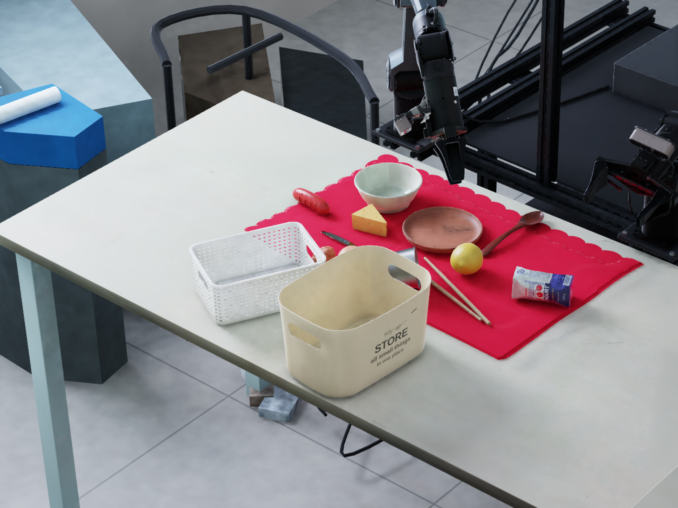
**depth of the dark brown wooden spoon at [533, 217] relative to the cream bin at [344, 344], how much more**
Approximately 0.51 m

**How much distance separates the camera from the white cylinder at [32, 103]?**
Approximately 4.25 m

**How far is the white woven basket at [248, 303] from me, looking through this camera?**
Approximately 3.42 m

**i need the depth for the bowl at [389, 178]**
Approximately 3.78 m

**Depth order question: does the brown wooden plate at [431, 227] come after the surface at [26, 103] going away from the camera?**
No

